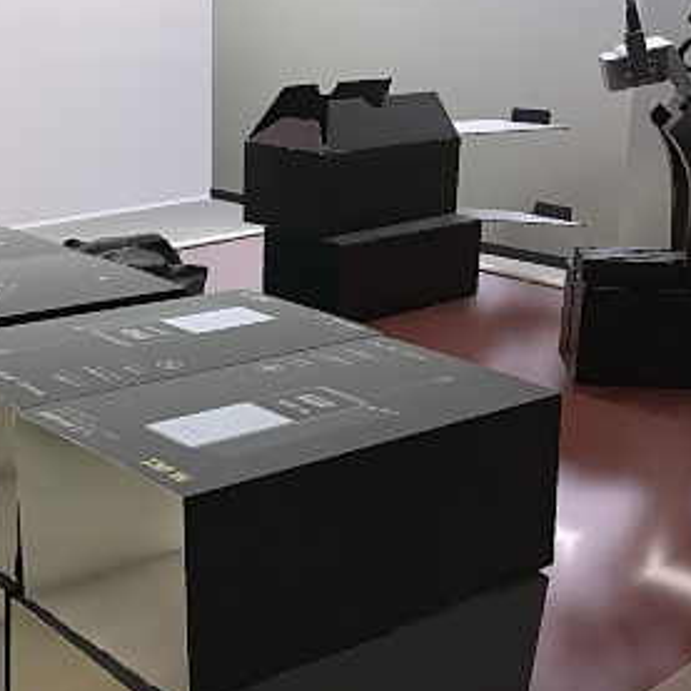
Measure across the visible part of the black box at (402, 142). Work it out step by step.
True size: about 11.2 cm
Edges: (398, 94), (409, 221)
Size in pixels = sqrt((409 - 398)^2 + (221 - 94)^2) = 127 px
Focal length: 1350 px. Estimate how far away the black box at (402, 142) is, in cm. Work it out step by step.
Depth = focal length * true size / size in pixels = 1350 * 11.2 / 127 = 119.1 cm
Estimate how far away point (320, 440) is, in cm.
45.9
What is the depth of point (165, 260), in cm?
112.9
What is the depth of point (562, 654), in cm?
61.8
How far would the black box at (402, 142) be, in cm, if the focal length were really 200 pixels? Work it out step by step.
Depth = focal length * true size / size in pixels = 200 * 11.2 / 127 = 17.6 cm
